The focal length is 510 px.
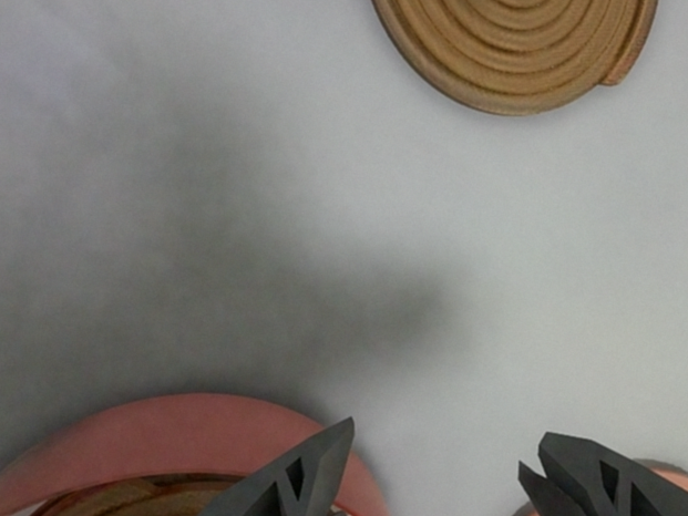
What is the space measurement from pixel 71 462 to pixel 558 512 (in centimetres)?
12.5

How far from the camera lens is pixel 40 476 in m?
0.146

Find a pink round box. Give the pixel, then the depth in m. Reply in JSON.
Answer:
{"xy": [145, 423], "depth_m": 0.163}

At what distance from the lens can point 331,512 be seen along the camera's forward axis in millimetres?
175

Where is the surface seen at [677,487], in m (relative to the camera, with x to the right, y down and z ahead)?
(0.063, 0.043, 0.088)

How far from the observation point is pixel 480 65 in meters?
0.180

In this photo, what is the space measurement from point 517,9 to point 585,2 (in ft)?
0.094

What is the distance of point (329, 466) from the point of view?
113 mm

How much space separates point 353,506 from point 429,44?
0.496ft

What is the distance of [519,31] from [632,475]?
0.503 feet

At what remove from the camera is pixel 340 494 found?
0.149 m

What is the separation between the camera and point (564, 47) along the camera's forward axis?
183mm

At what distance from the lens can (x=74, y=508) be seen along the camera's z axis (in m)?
0.151

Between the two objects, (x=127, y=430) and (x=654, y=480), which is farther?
(x=127, y=430)

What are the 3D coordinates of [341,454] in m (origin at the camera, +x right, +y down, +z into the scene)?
(0.001, 0.045, 0.118)

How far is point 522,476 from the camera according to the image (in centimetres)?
11.2

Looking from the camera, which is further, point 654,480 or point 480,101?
point 480,101

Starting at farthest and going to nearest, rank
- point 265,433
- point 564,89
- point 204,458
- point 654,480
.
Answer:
point 564,89 → point 265,433 → point 204,458 → point 654,480
